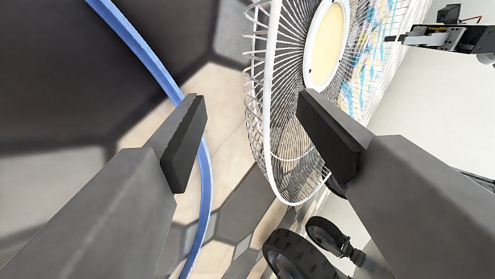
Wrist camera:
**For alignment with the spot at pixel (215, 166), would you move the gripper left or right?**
Left!

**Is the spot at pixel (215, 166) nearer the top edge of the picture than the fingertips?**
No.

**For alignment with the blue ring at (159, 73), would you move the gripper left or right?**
Left!

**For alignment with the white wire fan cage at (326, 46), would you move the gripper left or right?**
Right!

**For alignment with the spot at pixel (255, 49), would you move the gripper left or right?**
Right!

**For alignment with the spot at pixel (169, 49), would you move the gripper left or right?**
Left!

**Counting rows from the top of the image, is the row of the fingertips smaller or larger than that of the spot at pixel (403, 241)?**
Smaller.

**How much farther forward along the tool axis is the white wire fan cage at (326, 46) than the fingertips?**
Approx. 0.200 m.

